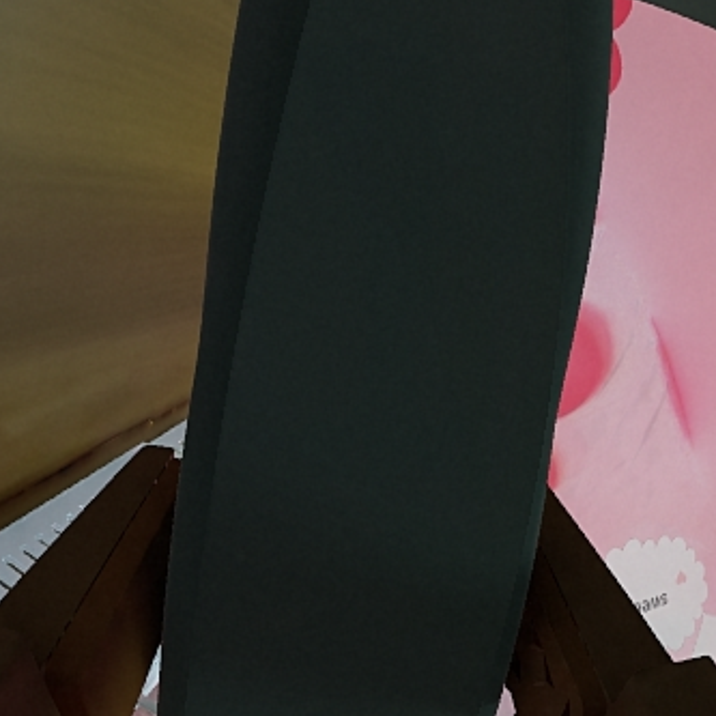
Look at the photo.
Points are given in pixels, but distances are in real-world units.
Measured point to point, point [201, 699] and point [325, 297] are 4 centimeters apart.
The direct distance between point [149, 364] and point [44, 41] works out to 17 centimeters.
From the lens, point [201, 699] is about 4 centimeters away.
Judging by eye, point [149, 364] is 27 centimeters from the camera.
